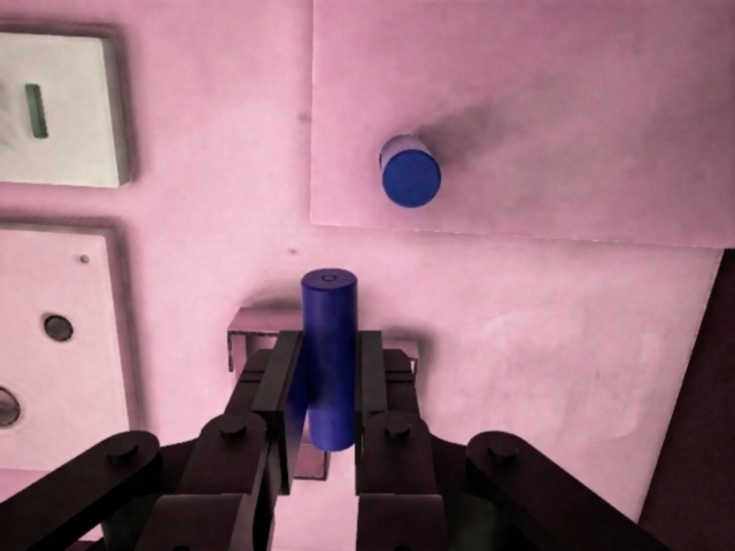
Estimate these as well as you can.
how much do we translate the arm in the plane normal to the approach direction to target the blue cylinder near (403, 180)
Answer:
19 millimeters right, 47 millimeters up.
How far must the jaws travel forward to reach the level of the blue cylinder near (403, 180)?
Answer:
About 19 millimeters.
